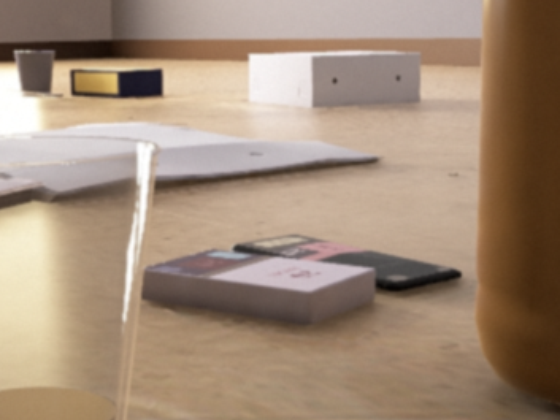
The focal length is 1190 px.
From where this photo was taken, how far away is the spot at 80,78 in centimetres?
221.7 cm
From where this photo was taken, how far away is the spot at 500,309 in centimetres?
39.4 cm
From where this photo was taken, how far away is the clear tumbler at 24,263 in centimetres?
30.2 cm
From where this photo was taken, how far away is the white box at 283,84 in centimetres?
188.6 cm
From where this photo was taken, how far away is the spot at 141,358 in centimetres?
44.8 cm
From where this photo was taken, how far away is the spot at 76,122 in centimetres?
159.4 cm
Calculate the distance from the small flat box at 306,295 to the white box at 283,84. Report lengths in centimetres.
141.2 cm
